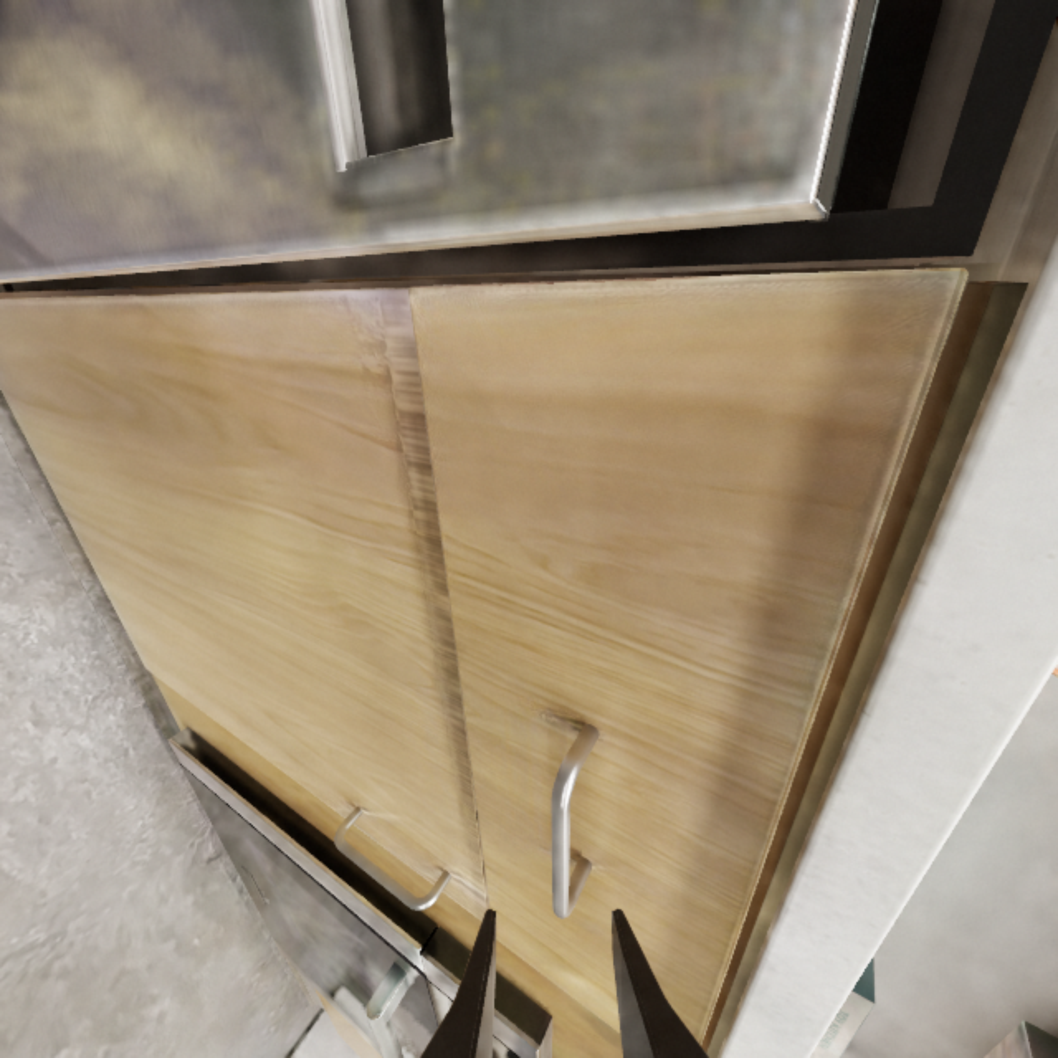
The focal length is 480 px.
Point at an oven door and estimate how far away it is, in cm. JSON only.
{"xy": [384, 972], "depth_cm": 53.0}
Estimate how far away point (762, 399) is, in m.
0.121
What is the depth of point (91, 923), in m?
0.759
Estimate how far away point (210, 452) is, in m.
0.299
